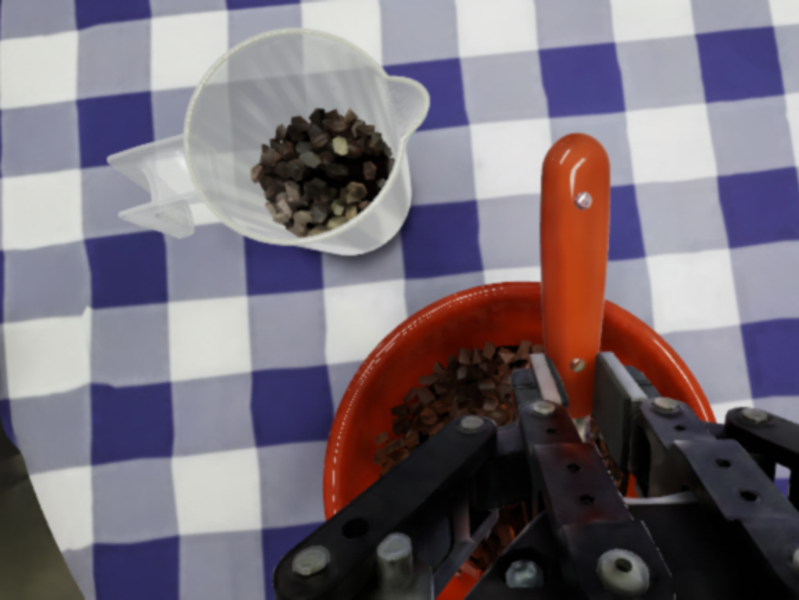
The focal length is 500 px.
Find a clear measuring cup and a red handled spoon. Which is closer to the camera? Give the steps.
Clear measuring cup: pixel (212, 159), depth ≈ 20.0 cm
Red handled spoon: pixel (586, 168), depth ≈ 13.7 cm
Depths: 13.7 < 20.0
Answer: red handled spoon
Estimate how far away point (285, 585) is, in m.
0.07
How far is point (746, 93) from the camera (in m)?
0.27
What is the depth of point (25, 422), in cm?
26.5
